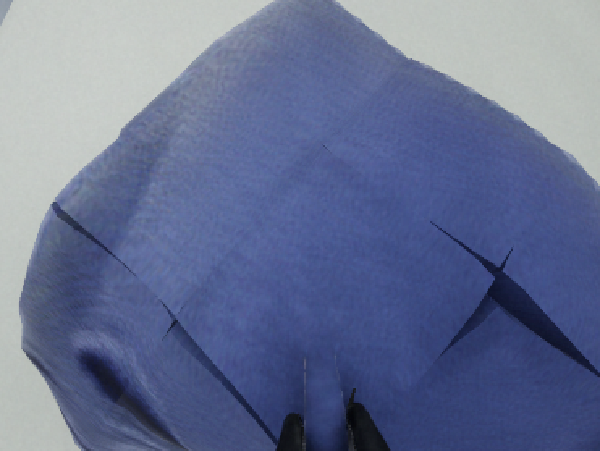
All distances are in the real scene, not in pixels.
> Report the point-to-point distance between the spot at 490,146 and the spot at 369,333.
76 millimetres
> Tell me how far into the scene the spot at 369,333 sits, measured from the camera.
104 millimetres
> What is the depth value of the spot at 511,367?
105 millimetres
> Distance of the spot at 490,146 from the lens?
120 millimetres
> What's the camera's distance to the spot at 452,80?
132 millimetres
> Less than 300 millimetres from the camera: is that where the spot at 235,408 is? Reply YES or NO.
YES
